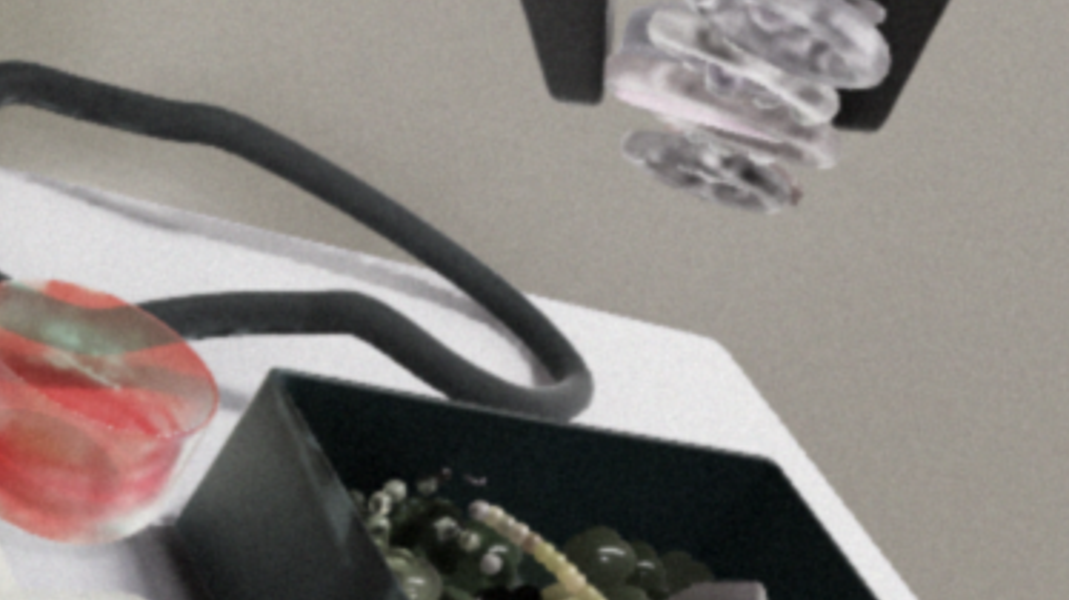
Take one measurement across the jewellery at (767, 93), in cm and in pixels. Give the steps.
Physical size ≈ 1.8 cm
Edges: (651, 3), (842, 152)
Size in pixels = √((842 - 651)² + (152 - 3)²) = 242 px
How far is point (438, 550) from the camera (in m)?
0.408
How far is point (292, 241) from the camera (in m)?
0.504
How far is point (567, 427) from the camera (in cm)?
43.0
